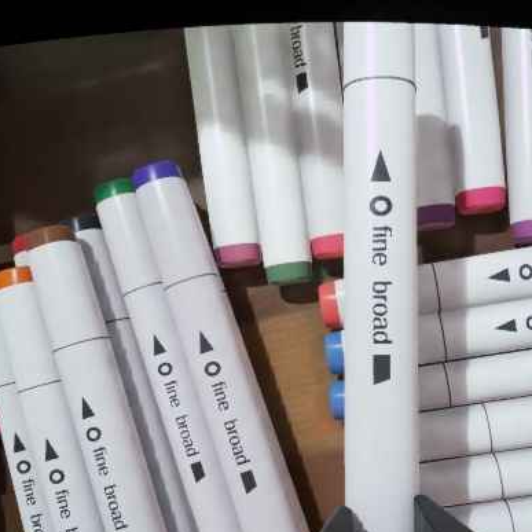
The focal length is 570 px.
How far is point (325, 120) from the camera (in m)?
0.176
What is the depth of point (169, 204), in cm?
16.5
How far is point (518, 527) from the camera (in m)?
0.168
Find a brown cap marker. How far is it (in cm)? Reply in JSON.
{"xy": [120, 470], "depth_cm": 16.4}
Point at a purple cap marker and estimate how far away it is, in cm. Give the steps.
Pixel: (248, 469)
Endpoints: (212, 438), (265, 421)
Apparent span = sqrt((265 - 212)**2 + (438 - 421)**2) = 56 px
Real span ~ 1.6 cm
Depth = focal length * real span / apparent span = 570 * 1.6 / 56 = 16.3 cm
